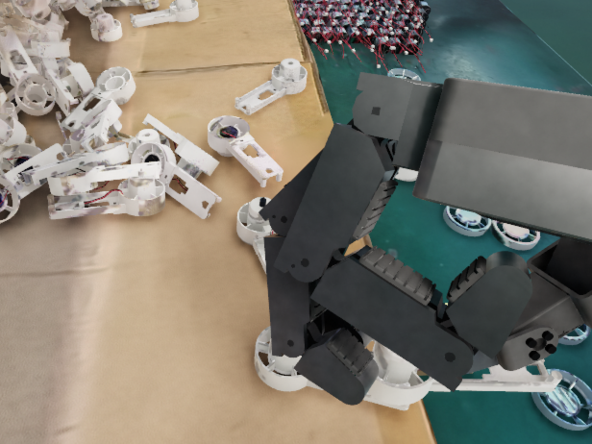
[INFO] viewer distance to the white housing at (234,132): 0.451 meters.
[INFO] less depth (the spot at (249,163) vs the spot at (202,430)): The spot at (202,430).
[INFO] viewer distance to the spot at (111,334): 0.305 meters.
